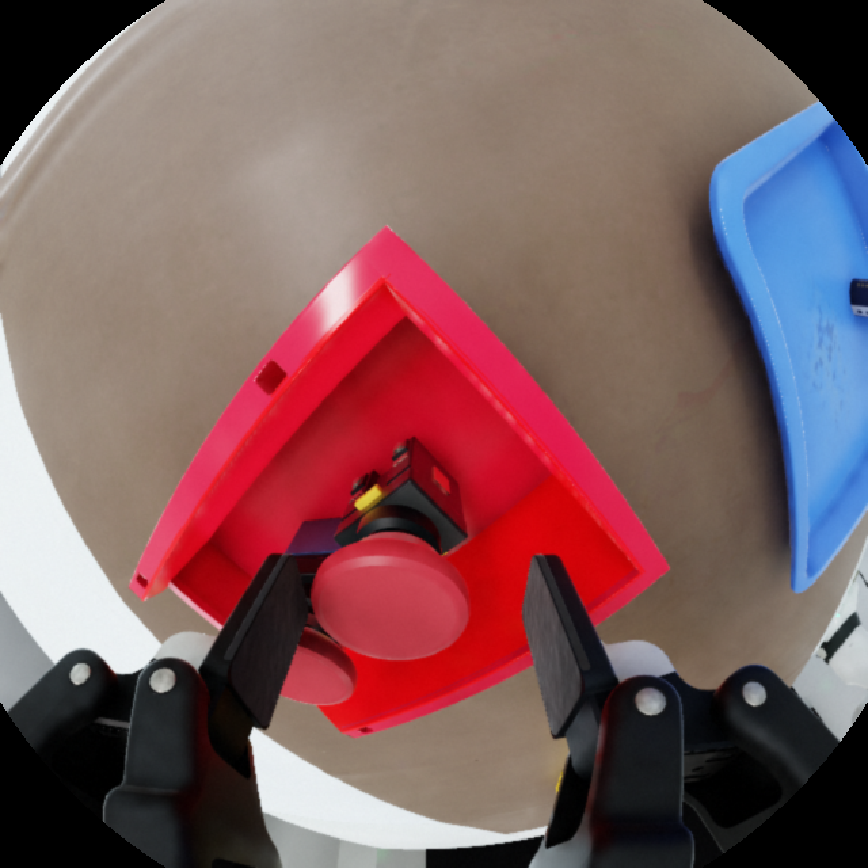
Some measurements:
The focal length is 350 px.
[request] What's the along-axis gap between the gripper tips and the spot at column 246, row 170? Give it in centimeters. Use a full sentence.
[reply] In the pointing direction, the distance still to close between the jaws and the spot at column 246, row 170 is 7.2cm.
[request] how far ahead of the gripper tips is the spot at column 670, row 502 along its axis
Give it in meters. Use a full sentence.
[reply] To be level with the spot at column 670, row 502, the gripper must still advance 0.074m.
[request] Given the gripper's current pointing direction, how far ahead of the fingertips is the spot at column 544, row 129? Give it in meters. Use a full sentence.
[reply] The fingertips would draw even with the spot at column 544, row 129 after a forward move of 0.073m.
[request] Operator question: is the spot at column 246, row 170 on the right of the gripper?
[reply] no
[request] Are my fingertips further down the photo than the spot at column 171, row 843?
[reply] No.
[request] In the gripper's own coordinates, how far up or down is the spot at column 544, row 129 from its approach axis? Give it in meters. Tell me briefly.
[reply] It's 0.153m up.
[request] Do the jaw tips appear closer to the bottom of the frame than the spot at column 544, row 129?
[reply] Yes.
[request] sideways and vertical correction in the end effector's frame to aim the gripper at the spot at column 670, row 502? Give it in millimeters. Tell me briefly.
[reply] Shift 136mm right and 26mm down.
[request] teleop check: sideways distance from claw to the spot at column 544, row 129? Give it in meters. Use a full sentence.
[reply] With respect to the gripper tips, the lateral displacement of the spot at column 544, row 129 is 0.053m right.
